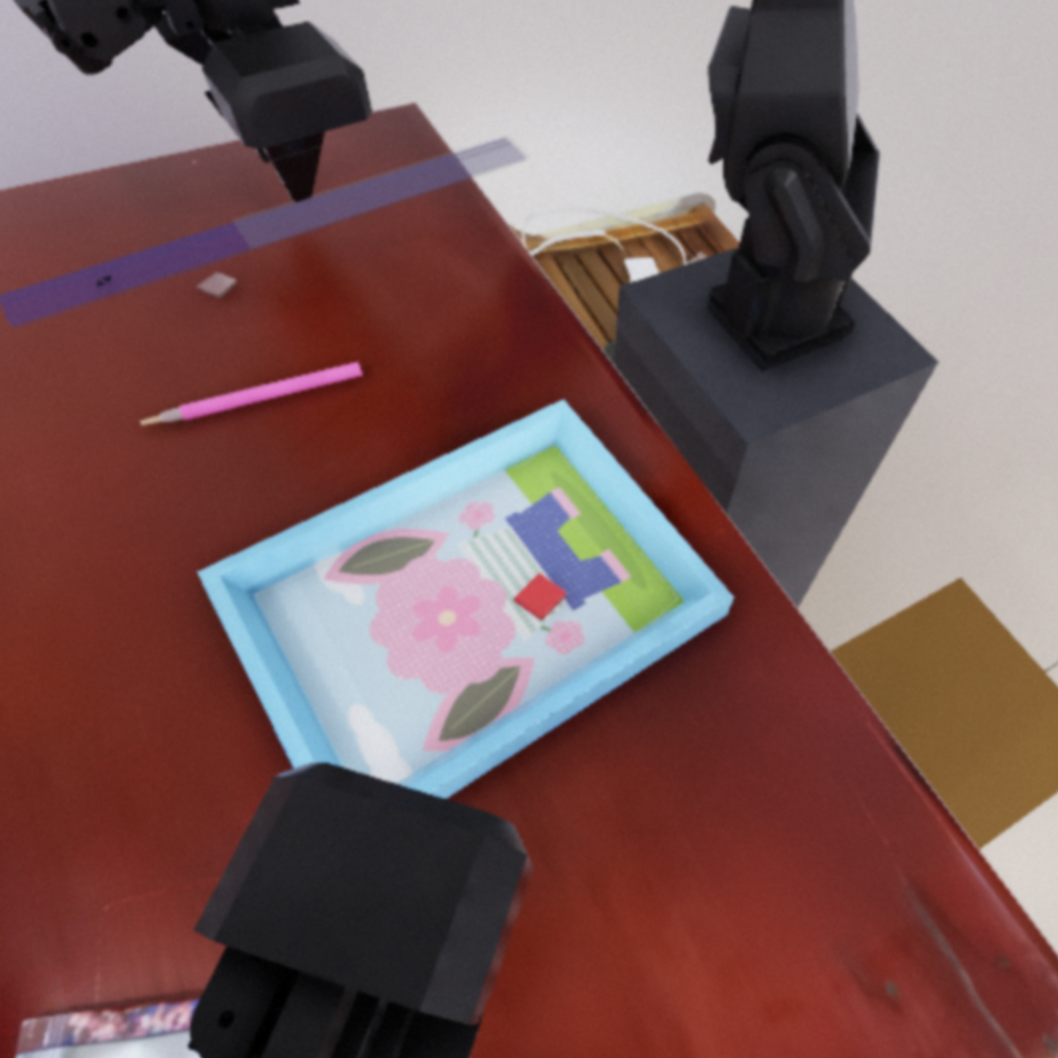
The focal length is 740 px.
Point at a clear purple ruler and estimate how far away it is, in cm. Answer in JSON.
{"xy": [197, 246], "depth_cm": 44.3}
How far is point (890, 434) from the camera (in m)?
0.49
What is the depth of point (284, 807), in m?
0.16
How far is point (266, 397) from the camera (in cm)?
38.5
